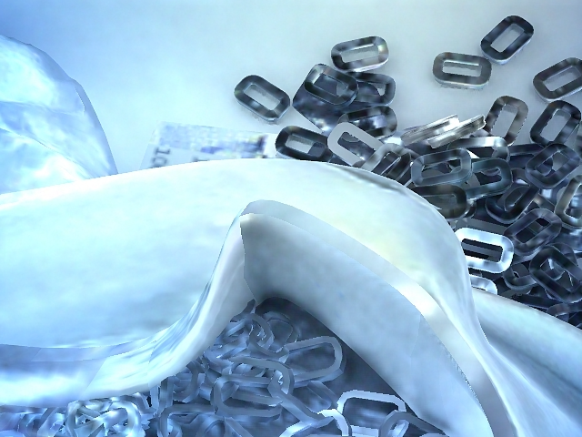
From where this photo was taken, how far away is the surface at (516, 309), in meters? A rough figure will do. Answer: 0.35 m
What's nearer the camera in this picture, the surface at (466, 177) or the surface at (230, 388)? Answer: the surface at (230, 388)
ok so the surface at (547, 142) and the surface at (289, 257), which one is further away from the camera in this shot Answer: the surface at (547, 142)
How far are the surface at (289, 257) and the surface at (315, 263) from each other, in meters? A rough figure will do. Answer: 0.01 m
